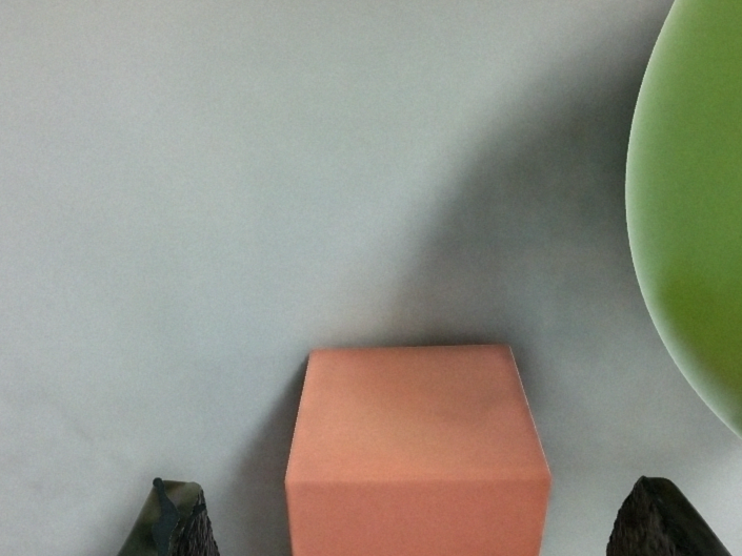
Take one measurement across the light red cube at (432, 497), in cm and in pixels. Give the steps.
Actual span ≈ 3.4 cm
Endpoints: (286, 498), (548, 497)
Apparent span = sqrt((548 - 286)^2 + (498 - 497)^2) = 262 px
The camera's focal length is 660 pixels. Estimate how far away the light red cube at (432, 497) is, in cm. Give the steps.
Depth = focal length * actual span / apparent span = 660 * 3.4 / 262 = 8.6 cm
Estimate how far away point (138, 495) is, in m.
0.13
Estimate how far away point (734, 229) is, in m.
0.05
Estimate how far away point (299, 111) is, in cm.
9.5
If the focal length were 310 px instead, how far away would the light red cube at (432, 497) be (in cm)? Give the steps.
Depth = focal length * actual span / apparent span = 310 * 3.4 / 262 = 4.0 cm
